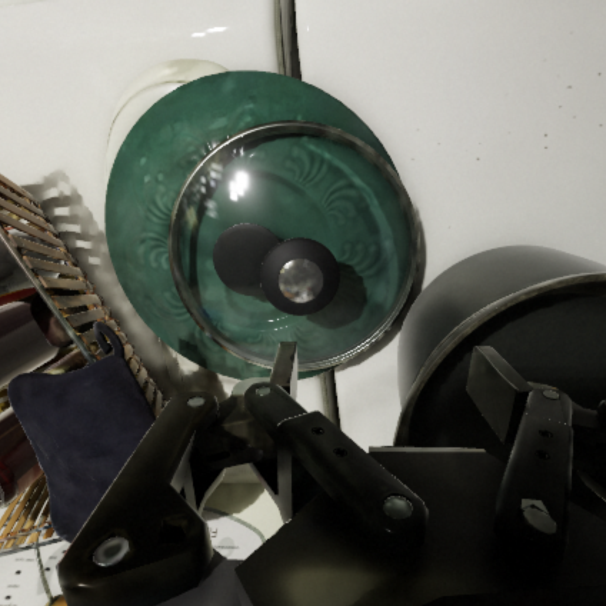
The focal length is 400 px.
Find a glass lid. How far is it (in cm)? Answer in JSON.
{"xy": [287, 259], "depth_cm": 25.4}
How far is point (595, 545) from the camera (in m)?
0.076
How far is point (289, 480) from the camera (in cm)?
9.8
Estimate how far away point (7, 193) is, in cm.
28.4
